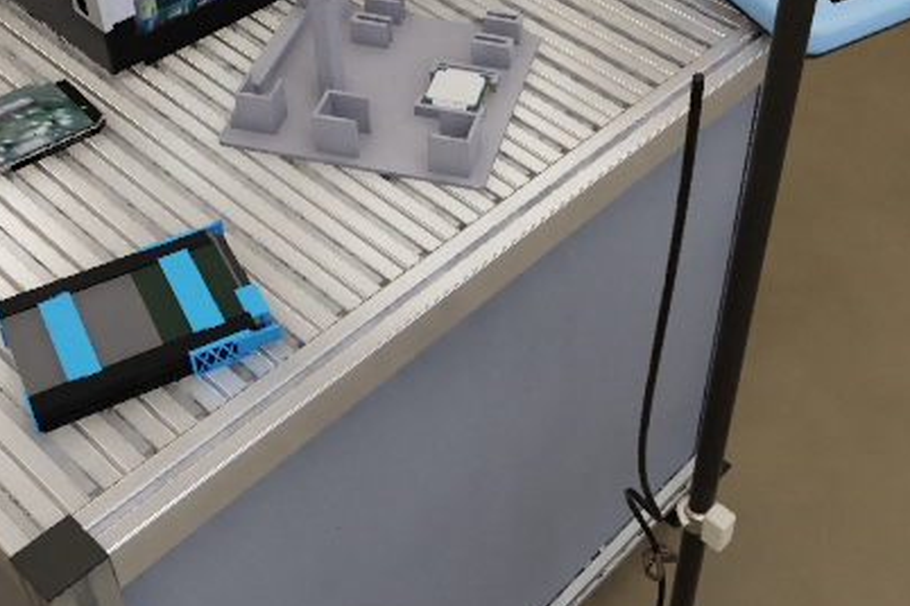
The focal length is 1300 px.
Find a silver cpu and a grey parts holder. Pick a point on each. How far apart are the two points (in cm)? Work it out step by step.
Silver cpu: pixel (474, 84), depth ≈ 110.5 cm
Grey parts holder: pixel (356, 102), depth ≈ 104.9 cm
Offset in the image plane ≈ 9.1 cm
Depth offset = 110.5 − 104.9 = 5.6 cm
Straight-line distance = √(offset in the image plane² + depth offset²) = √(9.1² + 5.6²) = 10.7 cm
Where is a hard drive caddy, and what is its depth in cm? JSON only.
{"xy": [198, 306], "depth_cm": 89.7}
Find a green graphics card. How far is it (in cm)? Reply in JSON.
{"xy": [48, 109], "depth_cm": 105.5}
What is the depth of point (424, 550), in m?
1.164
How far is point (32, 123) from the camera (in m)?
1.041
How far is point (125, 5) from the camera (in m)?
1.069
